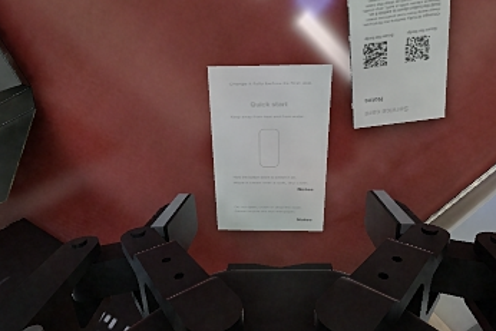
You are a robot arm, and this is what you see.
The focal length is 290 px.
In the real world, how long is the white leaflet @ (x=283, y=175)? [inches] 4.1 in.
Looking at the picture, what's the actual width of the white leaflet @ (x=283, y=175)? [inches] 2.8 in.
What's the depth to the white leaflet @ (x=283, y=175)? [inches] 7.3 in.
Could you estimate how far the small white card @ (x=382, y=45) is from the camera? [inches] 6.2 in.
